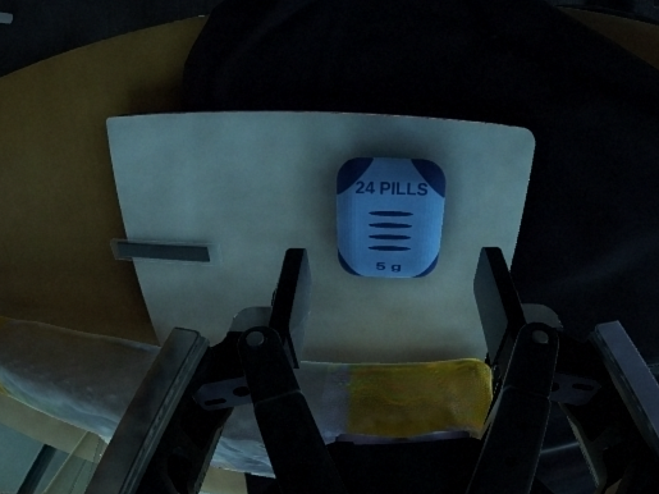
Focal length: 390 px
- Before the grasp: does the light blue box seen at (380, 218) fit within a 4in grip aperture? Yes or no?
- yes
